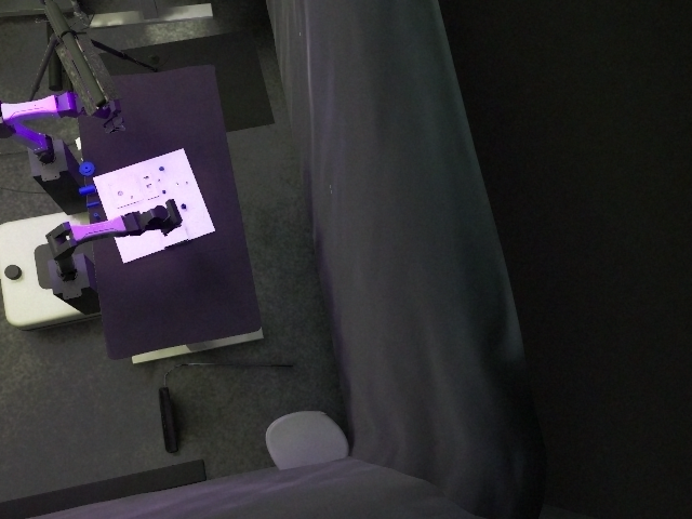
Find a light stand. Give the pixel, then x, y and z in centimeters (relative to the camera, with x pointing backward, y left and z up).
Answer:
(68, 40), at (-224.1, 90.8, 71.7)

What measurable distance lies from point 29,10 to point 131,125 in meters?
1.302

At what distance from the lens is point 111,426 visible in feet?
10.911

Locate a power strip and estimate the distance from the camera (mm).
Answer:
(164, 407), 3347 mm

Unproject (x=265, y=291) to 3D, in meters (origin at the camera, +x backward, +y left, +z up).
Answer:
(-3.575, 0.421, -0.167)

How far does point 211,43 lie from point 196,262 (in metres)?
1.632

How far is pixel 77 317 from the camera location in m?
3.253

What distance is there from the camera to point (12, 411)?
3.283 meters

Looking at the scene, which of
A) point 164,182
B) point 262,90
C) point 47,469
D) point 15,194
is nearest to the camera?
point 164,182

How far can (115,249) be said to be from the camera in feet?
9.050

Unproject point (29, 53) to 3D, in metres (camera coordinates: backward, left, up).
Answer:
(-3.708, 1.713, 1.116)

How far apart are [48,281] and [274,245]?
3.659ft

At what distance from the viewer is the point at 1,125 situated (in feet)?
7.816

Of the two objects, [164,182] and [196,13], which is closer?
[164,182]

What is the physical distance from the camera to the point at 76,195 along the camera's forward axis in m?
3.090

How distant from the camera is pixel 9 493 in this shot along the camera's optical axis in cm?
320.0

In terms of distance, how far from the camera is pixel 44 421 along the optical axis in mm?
3292

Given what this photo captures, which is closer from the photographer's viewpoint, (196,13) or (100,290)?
(100,290)

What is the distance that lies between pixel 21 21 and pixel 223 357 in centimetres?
215.6
